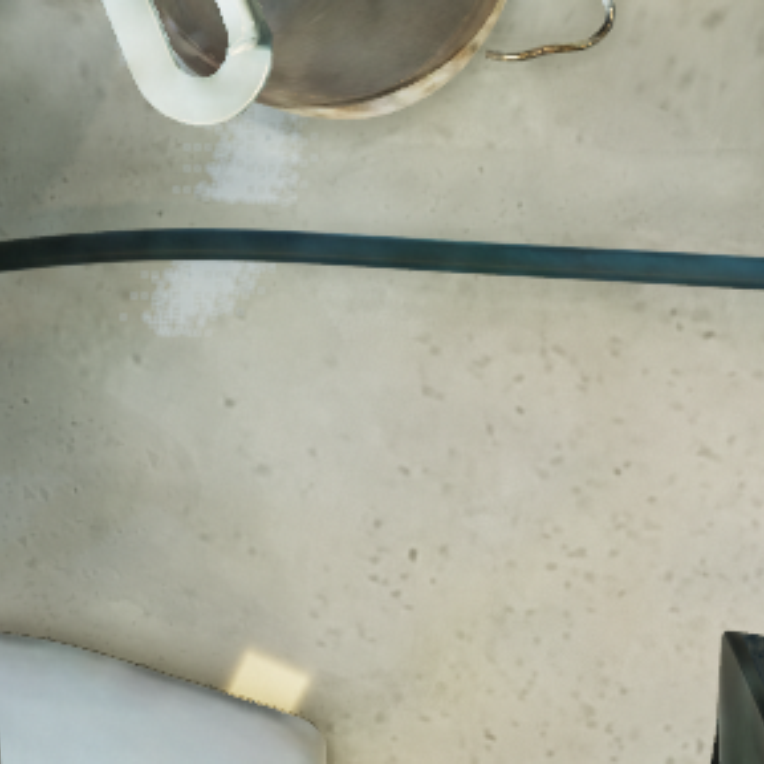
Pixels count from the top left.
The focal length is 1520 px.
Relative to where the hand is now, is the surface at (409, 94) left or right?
Right

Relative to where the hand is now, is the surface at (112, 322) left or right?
Left

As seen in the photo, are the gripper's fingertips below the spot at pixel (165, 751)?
No

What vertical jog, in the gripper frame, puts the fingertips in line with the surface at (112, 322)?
Down by 26 mm

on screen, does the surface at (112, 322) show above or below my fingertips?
Above

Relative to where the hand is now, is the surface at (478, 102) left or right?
Right

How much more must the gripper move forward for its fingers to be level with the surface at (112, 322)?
236 mm

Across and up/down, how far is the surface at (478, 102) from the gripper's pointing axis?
Right by 28 mm and up by 37 mm

